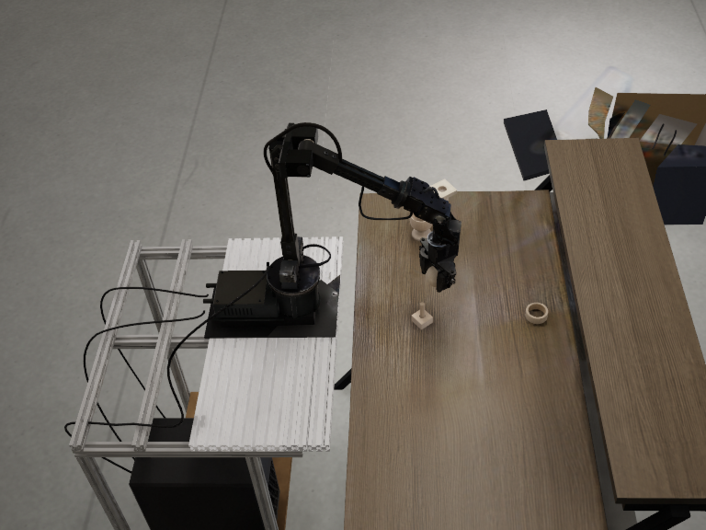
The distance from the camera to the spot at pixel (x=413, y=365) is 1.58 m.
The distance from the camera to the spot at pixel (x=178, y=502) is 1.77 m.
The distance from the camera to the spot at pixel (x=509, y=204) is 1.85 m.
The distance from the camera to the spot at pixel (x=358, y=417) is 1.51 m.
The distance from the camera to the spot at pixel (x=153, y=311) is 1.99 m.
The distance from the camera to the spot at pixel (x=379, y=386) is 1.55 m.
